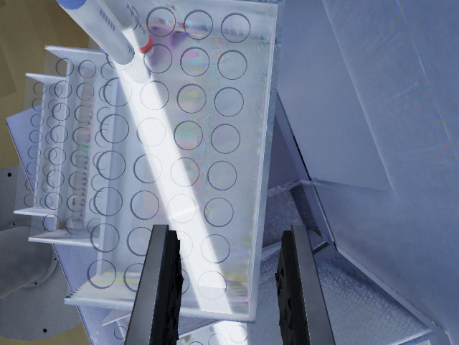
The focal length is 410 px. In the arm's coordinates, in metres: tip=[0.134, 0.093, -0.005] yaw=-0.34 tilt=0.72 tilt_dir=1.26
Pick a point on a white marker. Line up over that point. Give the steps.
White marker: pixel (120, 54)
Where the gripper would land: (233, 220)
Offset right in the picture ≈ -0.048 m
Offset up in the picture ≈ 0.072 m
Picture right, in the arm's axes = (cos(yaw), sin(yaw)) = (cos(-0.34), sin(-0.34)) = (0.943, -0.333)
Picture up, in the arm's axes = (-sin(yaw), cos(yaw)) = (0.333, 0.943)
Move = offset right * picture right + offset up * picture up = -0.048 * (0.943, -0.333) + 0.072 * (0.333, 0.943) = (-0.021, 0.084) m
Goal = tip + move = (0.134, 0.093) + (-0.021, 0.084) = (0.113, 0.177) m
Distance to move = sqrt((-0.021)^2 + 0.084^2) = 0.087 m
Already lined up (within 0.02 m)? 0.087 >= 0.02, so no
